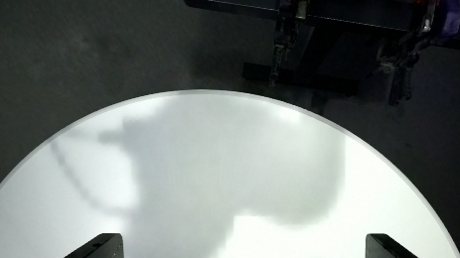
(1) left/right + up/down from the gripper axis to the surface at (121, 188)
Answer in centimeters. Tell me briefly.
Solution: It's 20.8cm to the left and 4.6cm down.
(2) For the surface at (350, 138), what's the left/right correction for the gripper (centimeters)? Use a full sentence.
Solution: Lining my fingers up with the surface at (350, 138) takes a sideways move of 16.1cm to the right.
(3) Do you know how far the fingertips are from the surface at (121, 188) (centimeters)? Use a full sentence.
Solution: The separation between the fingertips and the surface at (121, 188) measures 41.6cm.
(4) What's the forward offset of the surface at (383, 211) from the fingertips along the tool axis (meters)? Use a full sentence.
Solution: In the pointing direction, the distance still to close between the jaws and the surface at (383, 211) is 0.332m.
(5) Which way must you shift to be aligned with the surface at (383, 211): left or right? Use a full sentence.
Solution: Relative to the end effector, the surface at (383, 211) falls on the right.
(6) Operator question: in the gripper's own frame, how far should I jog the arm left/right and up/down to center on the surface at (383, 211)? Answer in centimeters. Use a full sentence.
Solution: It's 21.4cm to the right and 7.9cm down in the gripper's frame.
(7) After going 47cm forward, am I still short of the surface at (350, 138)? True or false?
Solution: False.
